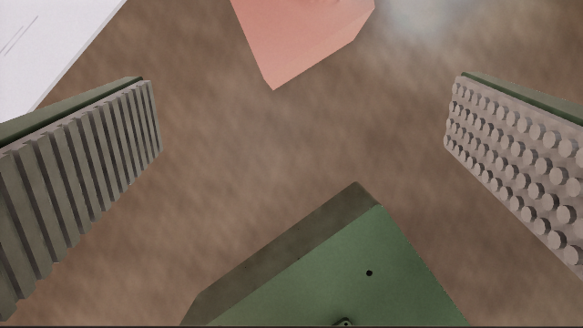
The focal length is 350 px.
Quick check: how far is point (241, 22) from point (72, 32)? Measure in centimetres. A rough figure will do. About 46 cm apart.
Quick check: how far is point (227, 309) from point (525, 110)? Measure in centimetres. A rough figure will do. About 70 cm apart.
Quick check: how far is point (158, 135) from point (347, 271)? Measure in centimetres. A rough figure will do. About 62 cm apart.
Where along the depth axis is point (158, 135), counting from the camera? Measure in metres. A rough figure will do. 0.11 m, roughly.
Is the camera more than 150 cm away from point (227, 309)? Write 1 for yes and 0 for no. 0
